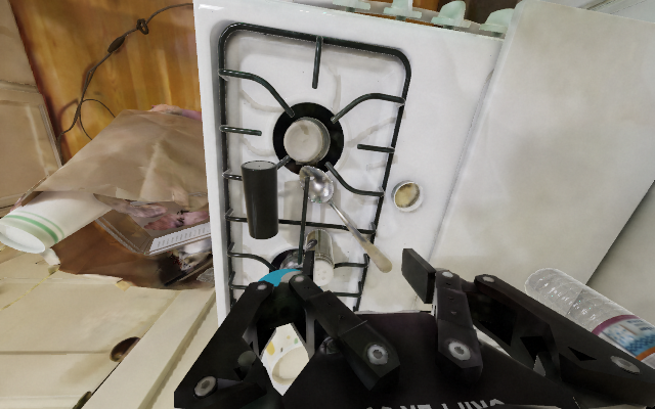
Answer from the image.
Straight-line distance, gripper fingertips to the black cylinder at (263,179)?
about 13.1 centimeters
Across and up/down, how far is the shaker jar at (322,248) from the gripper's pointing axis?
2.4 centimeters left; 4.5 centimeters down
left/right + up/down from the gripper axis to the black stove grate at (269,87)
8.3 centimeters left; 15.5 centimeters up
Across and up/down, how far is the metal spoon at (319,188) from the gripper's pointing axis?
2.8 centimeters left; 3.5 centimeters up
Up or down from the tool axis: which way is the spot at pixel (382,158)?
up
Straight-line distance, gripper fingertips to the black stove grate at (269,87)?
about 20.3 centimeters
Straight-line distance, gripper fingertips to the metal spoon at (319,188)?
about 16.9 centimeters
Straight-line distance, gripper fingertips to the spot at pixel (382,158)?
about 18.1 centimeters
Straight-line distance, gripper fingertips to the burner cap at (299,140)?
about 18.9 centimeters
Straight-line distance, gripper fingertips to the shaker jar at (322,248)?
about 13.2 centimeters
